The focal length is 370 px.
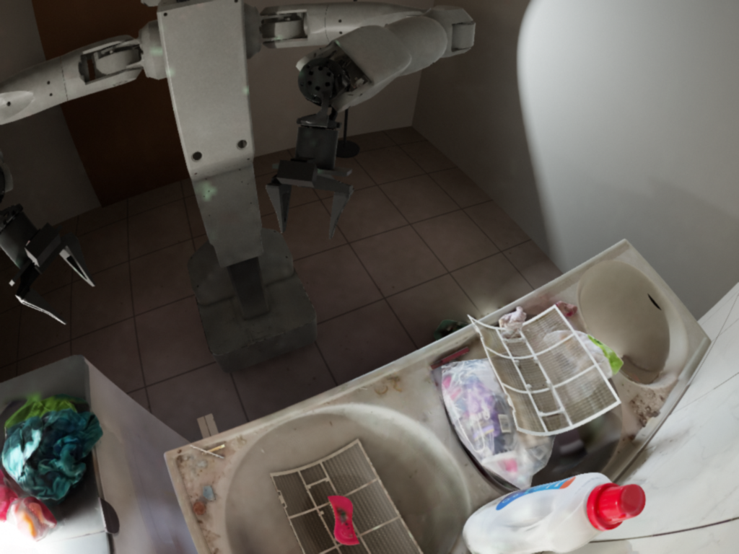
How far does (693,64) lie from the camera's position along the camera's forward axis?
1.01 metres

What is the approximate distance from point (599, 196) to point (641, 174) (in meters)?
0.32

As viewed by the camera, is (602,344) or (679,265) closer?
(602,344)

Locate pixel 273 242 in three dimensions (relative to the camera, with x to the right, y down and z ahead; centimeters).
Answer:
(-44.2, -15.8, 165.4)

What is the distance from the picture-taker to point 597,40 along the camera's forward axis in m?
1.42

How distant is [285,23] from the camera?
2.402 feet

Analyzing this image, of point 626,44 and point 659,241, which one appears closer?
point 626,44

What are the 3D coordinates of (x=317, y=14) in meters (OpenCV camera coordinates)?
(-0.123, -0.615, 0.704)

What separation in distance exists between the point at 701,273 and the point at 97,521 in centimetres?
241.4

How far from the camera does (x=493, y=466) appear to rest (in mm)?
601

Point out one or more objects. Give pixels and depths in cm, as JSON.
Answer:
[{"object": "teal green cloth", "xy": [45, 449], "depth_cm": 46.1}, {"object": "red scrub brush", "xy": [343, 530], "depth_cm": 62.2}, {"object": "orange pink cloth", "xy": [37, 526], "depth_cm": 35.2}, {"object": "white detergent bottle", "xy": [522, 529], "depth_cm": 40.7}, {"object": "white filter", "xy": [556, 401], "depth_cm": 63.2}]

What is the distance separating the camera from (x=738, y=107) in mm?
894

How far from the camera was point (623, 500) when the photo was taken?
0.29 metres

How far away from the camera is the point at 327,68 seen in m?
0.41

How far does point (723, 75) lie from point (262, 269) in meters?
2.32

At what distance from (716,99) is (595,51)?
721 millimetres

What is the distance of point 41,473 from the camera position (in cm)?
42.1

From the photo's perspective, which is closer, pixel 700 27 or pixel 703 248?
pixel 700 27
